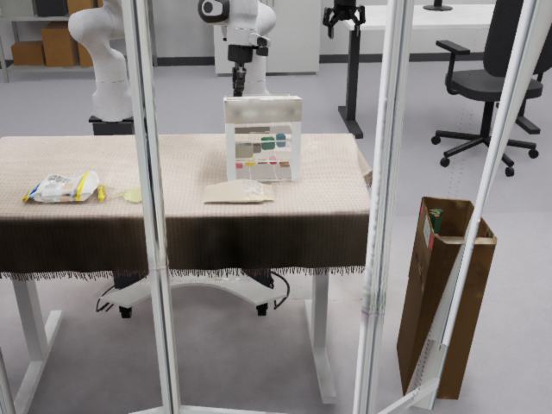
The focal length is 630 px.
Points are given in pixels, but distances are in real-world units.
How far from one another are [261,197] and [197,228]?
0.623ft

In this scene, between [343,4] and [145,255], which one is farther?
[343,4]

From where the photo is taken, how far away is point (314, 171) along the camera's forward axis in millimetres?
1900

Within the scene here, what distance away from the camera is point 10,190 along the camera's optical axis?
1778mm

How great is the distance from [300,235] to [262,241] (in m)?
0.103

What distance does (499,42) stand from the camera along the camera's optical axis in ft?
10.829

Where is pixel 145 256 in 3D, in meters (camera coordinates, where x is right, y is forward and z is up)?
(-0.351, 1.701, -0.133)

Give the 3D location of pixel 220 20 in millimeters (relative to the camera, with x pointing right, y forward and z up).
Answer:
(-162, 1850, 545)

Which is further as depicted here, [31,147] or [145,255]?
[31,147]

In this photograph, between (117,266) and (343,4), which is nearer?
(117,266)

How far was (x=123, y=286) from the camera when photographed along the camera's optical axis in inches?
102.65

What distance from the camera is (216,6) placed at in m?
1.833

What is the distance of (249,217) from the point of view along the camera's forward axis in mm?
1665

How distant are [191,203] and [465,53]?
7.468 feet

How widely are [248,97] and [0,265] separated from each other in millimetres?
831

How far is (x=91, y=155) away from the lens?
2007mm

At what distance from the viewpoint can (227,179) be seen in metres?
1.844
